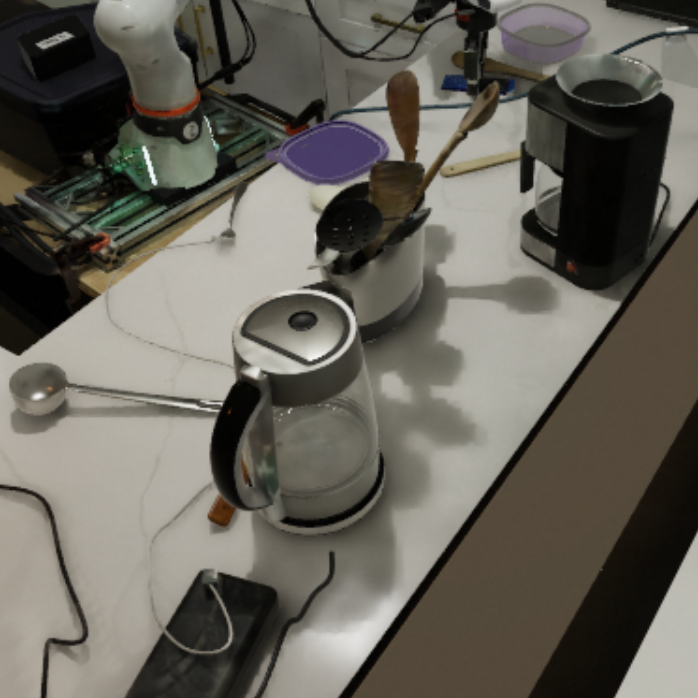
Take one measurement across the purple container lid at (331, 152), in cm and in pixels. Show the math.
Physical size ≈ 17.7 cm
Edges: (286, 168), (381, 136)
Size in the image = √((381 - 286)² + (168 - 136)²) = 100 px
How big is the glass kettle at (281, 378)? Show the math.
Physical size ≈ 24.7 cm
Edges: (266, 296), (307, 519)
Size in the image = √((307 - 266)² + (519 - 296)²) = 227 px
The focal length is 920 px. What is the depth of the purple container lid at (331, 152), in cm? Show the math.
Depth = focal length × physical size / size in the image = 920 × 17.7 / 100 = 162.8 cm
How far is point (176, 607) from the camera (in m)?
0.95
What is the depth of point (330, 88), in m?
2.53
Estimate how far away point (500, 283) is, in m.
1.32
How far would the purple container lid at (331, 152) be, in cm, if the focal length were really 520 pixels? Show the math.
Depth = focal length × physical size / size in the image = 520 × 17.7 / 100 = 92.0 cm
